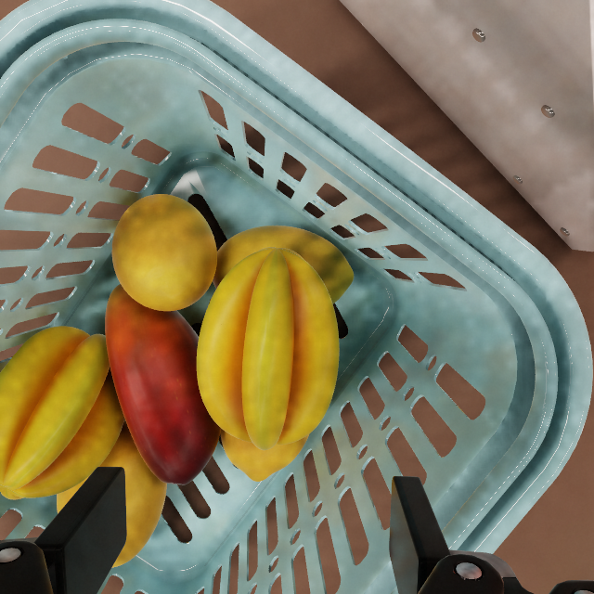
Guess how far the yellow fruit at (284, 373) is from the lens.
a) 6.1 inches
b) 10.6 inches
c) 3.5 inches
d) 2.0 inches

b

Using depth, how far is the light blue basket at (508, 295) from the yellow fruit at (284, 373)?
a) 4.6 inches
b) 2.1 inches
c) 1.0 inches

a

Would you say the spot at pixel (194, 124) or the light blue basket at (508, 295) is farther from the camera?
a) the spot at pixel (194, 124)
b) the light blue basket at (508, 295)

a

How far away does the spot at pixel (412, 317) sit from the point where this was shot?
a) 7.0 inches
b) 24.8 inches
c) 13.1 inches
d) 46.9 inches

c

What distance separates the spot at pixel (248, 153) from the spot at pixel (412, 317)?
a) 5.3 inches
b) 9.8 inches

a

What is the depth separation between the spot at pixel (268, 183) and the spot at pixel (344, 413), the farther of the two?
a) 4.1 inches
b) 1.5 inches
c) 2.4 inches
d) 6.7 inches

c

